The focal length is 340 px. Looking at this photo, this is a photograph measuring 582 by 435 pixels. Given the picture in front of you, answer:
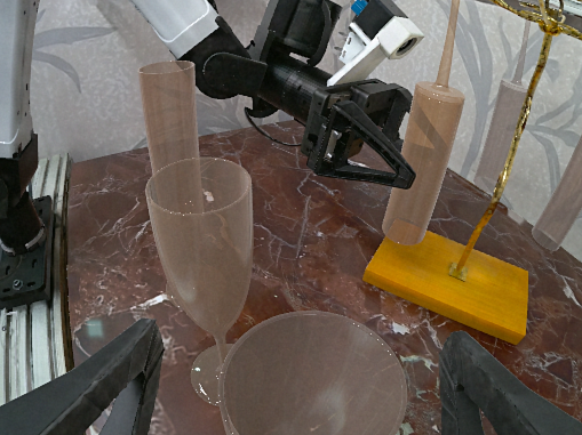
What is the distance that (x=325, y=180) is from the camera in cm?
56.9

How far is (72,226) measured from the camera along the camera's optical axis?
42.6 centimetres

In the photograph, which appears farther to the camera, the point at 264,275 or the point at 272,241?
the point at 272,241

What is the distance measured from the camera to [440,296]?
35.0 centimetres

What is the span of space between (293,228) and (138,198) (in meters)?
0.25

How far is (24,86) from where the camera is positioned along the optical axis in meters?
0.24

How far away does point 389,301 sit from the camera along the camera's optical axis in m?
0.37

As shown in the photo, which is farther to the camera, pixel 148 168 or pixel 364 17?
pixel 148 168

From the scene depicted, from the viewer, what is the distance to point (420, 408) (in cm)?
26.7

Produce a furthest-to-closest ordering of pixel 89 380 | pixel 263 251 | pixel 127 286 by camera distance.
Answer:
pixel 263 251, pixel 127 286, pixel 89 380

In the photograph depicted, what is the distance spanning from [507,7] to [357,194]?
1.232ft

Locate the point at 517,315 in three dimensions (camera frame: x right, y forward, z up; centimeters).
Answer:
(26.6, 32.3, -12.1)

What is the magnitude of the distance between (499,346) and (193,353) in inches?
13.07

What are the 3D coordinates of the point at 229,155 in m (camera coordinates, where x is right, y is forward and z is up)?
(-0.117, 0.620, 0.116)

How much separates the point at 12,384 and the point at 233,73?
388 millimetres

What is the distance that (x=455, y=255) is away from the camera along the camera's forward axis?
0.41 metres

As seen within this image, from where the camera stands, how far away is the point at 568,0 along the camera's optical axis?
0.31 metres
